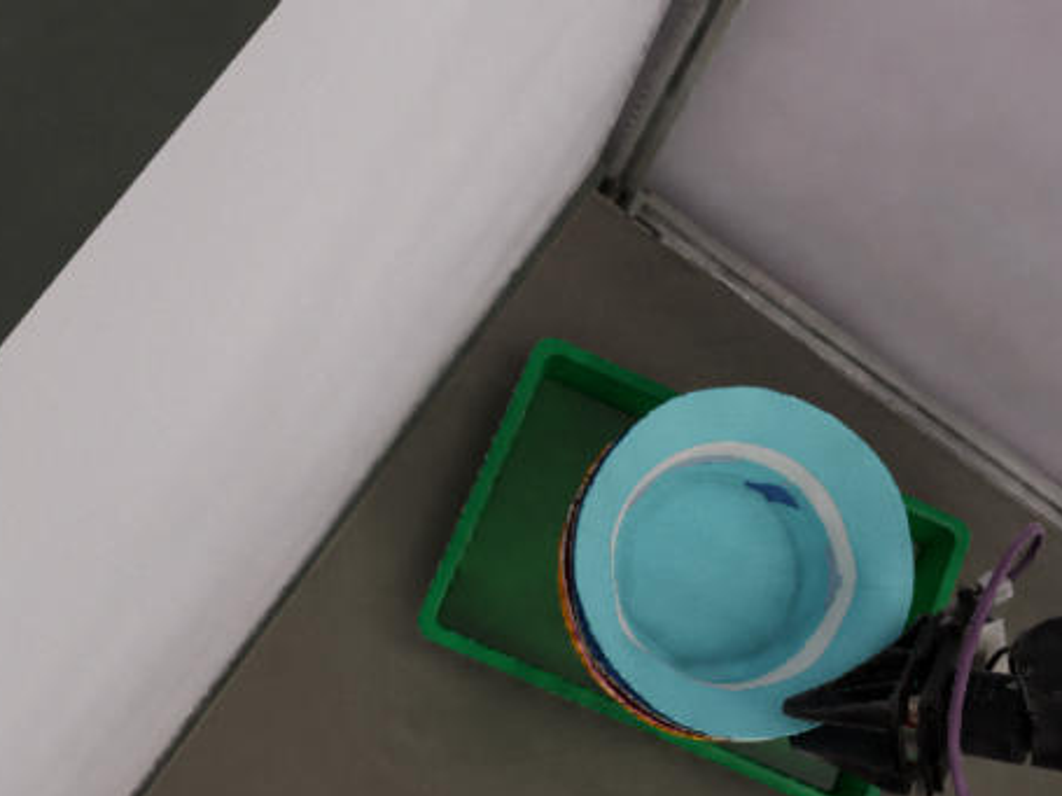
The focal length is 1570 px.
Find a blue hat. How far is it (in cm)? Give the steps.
Pixel: (654, 566)
Opposite edges: (628, 683), (854, 433)
Span in the image = sqrt((854 - 628)**2 + (683 - 433)**2) = 337 px
Real span ~ 23.6 cm
Depth = focal length * real span / span in the image = 1570 * 23.6 / 337 = 109.9 cm
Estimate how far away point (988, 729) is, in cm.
100.7
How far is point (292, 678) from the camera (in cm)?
120.3
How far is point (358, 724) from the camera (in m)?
1.204
